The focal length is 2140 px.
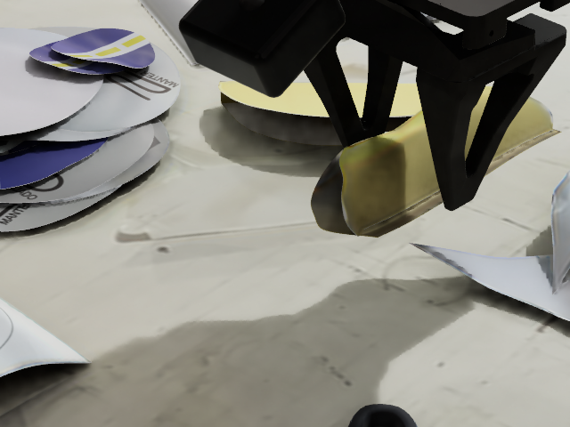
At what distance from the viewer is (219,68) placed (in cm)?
74.5

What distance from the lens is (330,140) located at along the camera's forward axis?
3.275 feet

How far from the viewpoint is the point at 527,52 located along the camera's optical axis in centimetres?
79.1

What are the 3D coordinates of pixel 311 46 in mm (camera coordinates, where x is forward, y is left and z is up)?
(736, -9, 57)

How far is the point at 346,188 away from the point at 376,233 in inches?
0.81

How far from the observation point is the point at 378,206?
0.819m

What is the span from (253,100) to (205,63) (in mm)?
245

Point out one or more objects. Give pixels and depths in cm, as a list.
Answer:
- curled yellow sheet [385, 201]: 82.1 cm
- pale grey label [68, 137]: 97.6 cm

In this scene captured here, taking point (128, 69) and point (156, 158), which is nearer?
point (156, 158)

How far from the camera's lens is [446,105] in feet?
2.550

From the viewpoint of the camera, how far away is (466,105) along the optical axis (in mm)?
779

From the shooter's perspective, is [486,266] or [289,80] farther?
[486,266]

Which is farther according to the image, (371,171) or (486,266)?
(486,266)

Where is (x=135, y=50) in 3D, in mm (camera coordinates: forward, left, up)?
(1049, 73, 80)

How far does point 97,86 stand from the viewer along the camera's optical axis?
1.016 meters

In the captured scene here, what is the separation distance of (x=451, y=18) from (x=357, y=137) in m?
0.109

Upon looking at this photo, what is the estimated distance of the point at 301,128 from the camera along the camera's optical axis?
100.8 centimetres

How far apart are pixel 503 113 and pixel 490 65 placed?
0.152 feet
